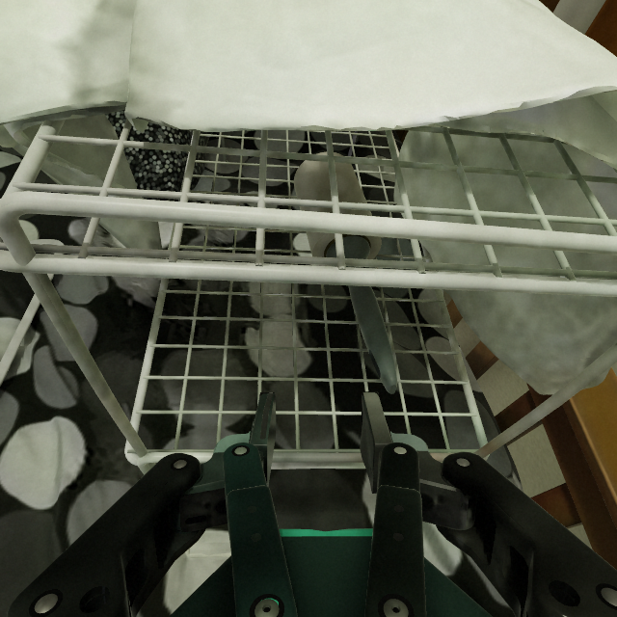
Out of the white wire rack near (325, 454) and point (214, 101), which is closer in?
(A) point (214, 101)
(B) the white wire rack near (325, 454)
A
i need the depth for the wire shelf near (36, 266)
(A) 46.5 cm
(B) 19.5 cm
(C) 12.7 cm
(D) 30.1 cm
C
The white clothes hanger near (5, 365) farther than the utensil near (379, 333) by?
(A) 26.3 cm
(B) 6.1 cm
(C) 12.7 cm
C
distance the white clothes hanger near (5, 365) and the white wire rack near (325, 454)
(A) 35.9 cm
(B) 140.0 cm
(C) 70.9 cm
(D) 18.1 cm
A
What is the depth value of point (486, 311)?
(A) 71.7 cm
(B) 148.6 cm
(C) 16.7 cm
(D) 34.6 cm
D
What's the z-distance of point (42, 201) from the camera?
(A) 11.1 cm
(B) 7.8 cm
A
